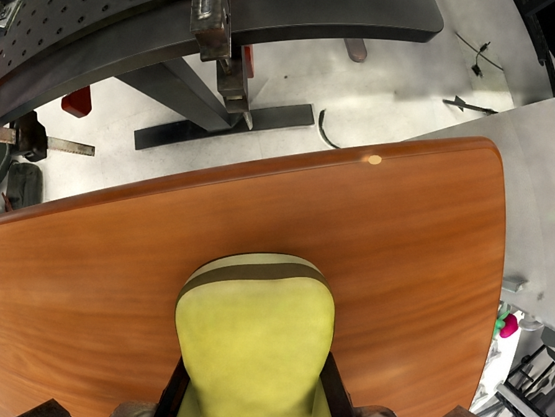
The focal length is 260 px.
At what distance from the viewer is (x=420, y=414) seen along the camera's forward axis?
13.4 cm

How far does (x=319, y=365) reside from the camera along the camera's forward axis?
65 millimetres

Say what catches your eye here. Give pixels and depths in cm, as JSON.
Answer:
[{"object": "pink plush beet", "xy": [506, 321], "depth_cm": 42.9}, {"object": "yellow block", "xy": [245, 343], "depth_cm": 6.0}]

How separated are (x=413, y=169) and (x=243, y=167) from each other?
0.08 m

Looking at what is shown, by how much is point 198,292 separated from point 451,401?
0.21 m

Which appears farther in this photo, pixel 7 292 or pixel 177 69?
pixel 177 69

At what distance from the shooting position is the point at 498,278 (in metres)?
0.12

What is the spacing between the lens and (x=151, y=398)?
126 mm

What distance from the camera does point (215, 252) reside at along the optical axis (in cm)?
11.7

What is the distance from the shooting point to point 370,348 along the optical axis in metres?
0.12

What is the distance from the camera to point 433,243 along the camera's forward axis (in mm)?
120

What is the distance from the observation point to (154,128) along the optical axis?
2.566ft

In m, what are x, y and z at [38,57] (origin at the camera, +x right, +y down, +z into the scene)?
(-0.214, -0.134, 0.138)

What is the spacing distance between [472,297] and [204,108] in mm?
566

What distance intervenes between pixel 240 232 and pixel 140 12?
7.22 inches

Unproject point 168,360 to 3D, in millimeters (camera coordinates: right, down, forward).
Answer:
(-60, 87, 123)

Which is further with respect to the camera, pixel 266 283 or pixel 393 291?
pixel 393 291

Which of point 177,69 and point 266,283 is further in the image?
point 177,69
